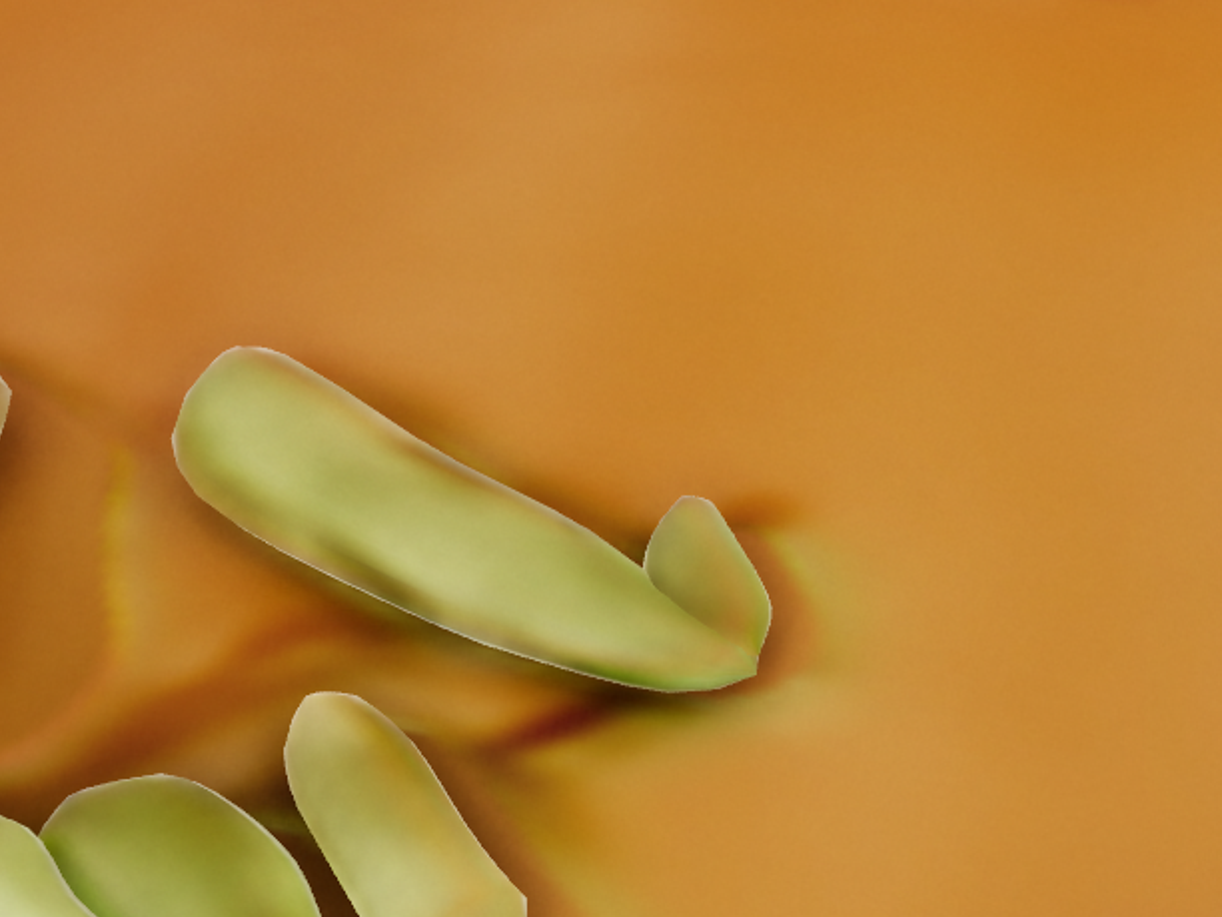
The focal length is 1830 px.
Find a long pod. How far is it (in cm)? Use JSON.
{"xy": [290, 492], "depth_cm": 13.3}
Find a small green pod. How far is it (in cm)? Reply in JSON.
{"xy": [390, 810], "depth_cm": 11.2}
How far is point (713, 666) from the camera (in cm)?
12.5
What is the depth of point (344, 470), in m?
0.133
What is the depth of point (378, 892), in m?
0.108
